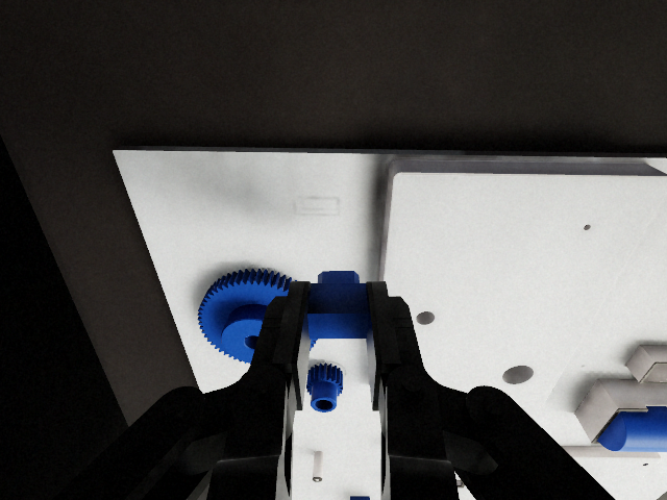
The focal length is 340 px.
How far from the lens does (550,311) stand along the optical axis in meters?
0.164

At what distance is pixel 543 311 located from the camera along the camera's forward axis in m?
0.164

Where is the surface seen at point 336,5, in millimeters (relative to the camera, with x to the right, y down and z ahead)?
(1, -83, 117)

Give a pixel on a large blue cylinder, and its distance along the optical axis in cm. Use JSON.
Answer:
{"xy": [631, 430], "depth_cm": 19.3}

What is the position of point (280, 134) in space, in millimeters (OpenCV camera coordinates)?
(-21, -47, 141)

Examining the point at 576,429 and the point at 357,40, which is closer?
the point at 357,40

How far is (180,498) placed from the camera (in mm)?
82

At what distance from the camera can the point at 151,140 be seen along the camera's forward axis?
14.5 cm

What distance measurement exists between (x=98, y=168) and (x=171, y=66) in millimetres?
58

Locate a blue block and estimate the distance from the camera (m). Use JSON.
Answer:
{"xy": [343, 292], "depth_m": 0.123}

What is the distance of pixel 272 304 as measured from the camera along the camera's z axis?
0.116 meters

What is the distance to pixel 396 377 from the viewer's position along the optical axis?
0.281 ft

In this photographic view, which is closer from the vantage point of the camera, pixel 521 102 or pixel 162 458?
pixel 162 458

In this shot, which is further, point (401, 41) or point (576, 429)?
point (576, 429)

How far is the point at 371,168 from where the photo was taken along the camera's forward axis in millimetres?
141

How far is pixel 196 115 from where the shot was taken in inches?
5.45

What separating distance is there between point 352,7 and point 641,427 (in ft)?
0.863

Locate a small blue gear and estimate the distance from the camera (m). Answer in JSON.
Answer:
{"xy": [330, 388], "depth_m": 0.201}

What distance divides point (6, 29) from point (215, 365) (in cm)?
17.9
